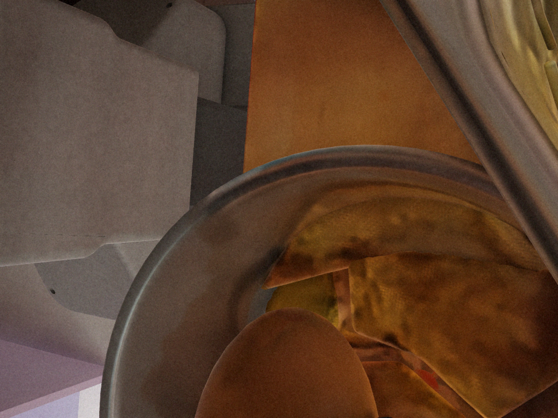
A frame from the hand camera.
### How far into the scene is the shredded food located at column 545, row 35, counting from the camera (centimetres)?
13.4 centimetres

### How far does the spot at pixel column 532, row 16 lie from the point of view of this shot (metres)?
0.171 metres

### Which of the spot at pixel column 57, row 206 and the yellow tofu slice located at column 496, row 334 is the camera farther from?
The spot at pixel column 57, row 206

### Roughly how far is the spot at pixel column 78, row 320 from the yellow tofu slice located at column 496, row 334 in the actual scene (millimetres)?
1270 millimetres

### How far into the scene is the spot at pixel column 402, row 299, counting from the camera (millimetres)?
241 millimetres

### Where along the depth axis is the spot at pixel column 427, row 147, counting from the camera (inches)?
10.5 inches

